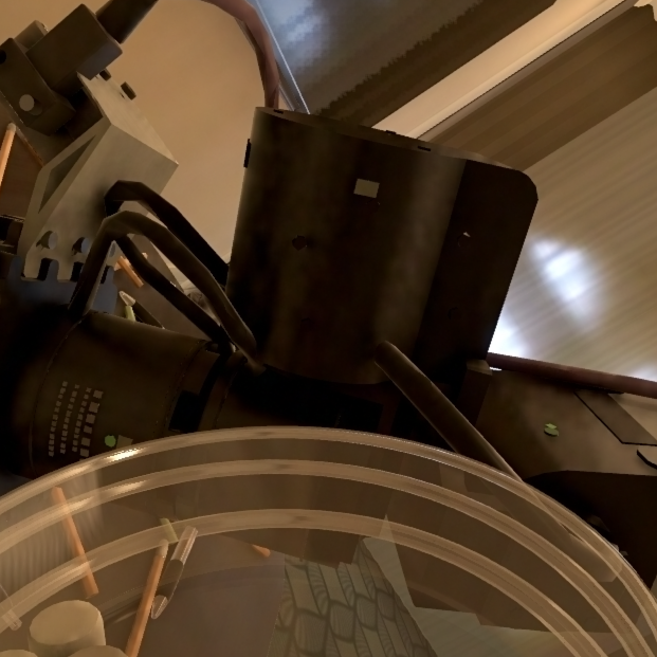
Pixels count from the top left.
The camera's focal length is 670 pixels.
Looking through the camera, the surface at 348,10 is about 105.1 centimetres away.
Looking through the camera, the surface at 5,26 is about 68.6 centimetres away.
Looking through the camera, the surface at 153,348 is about 19.5 centimetres away.
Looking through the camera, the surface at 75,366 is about 18.8 centimetres away.
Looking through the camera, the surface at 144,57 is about 91.8 centimetres away.
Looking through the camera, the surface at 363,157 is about 15.0 centimetres away.
